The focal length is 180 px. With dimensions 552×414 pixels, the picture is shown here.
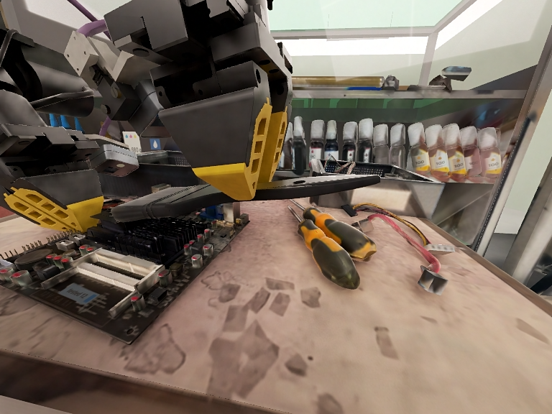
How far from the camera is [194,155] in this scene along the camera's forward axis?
0.345ft

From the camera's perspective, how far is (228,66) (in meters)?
0.092

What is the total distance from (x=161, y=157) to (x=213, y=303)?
1.449 feet

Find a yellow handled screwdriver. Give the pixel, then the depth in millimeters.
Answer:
(334, 269), 152 millimeters

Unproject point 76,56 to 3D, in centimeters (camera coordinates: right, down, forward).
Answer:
(-12.7, -9.6, 11.5)

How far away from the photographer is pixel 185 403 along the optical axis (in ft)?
0.284

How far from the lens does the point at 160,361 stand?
0.102m

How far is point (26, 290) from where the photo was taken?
13.5 cm

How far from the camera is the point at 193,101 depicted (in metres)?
0.100

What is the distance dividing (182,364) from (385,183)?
0.325 meters

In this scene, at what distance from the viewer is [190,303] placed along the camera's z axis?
136 mm

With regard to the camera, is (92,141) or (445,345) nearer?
(445,345)

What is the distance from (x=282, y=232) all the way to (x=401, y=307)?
0.456 ft

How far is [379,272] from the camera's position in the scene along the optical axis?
179 mm

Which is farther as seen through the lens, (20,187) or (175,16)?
(20,187)

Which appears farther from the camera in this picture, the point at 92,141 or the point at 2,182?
the point at 92,141

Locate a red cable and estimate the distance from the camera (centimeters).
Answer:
[430,278], 14.4 centimeters

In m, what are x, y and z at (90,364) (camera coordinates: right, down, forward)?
(-0.101, 0.086, 0.099)

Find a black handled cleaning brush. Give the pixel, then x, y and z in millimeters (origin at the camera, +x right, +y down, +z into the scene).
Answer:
(312, 187), at (24, -13, 118)

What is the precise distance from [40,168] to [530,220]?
966 millimetres
